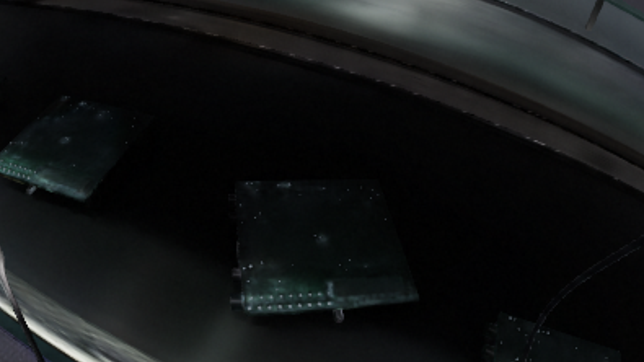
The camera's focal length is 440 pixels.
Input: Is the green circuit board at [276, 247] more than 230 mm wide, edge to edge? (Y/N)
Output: N
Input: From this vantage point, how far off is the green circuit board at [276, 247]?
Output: about 235 mm
